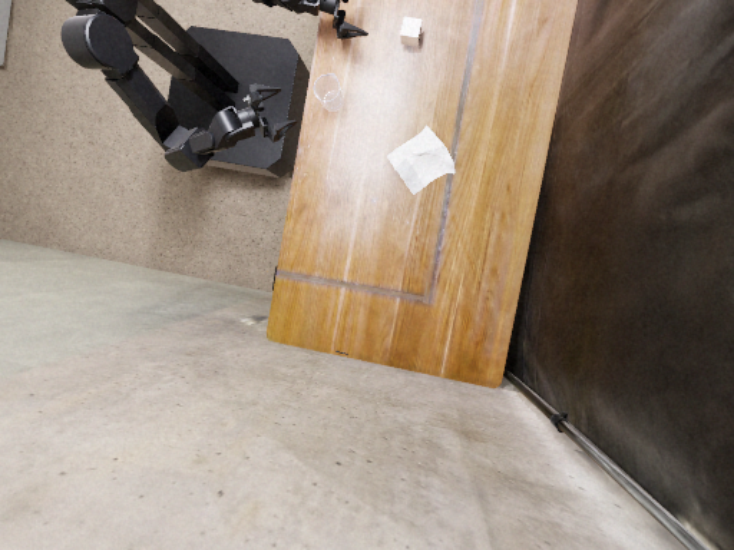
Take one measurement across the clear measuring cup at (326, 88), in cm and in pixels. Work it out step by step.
True size: about 10.7 cm
Opposite edges: (322, 74), (333, 111)
Size in pixels = sqrt((333 - 322)^2 + (111 - 74)^2) = 39 px
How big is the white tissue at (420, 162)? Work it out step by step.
True size: about 15.2 cm
Opposite edges: (401, 176), (445, 146)
Size in pixels = sqrt((445 - 401)^2 + (176 - 146)^2) = 53 px
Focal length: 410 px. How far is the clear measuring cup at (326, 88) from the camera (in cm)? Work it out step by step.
Depth = focal length * true size / size in pixels = 410 * 10.7 / 39 = 112.5 cm
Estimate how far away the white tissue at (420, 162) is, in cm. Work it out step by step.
Depth = focal length * true size / size in pixels = 410 * 15.2 / 53 = 117.6 cm
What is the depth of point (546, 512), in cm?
64.6
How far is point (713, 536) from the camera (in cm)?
49.3
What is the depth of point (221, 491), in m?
0.558
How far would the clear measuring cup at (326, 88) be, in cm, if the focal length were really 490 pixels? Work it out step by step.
Depth = focal length * true size / size in pixels = 490 * 10.7 / 39 = 134.4 cm
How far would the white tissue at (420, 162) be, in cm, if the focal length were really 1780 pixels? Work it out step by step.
Depth = focal length * true size / size in pixels = 1780 * 15.2 / 53 = 510.5 cm
